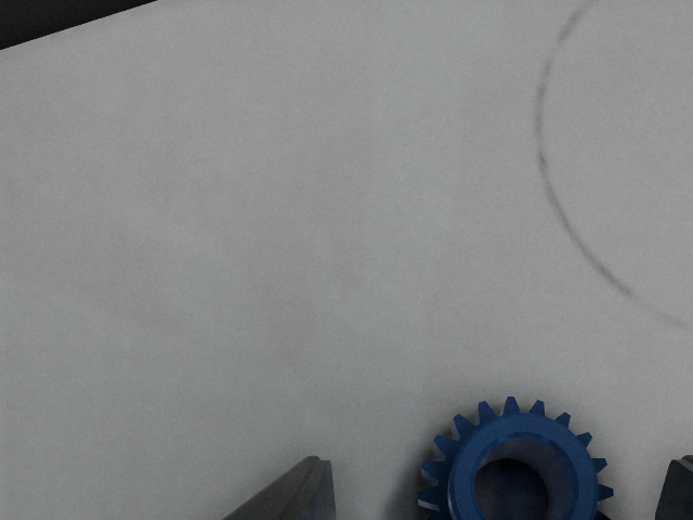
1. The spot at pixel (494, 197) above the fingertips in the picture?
yes
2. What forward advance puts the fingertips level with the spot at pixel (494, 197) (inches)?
approximately 1.7 inches
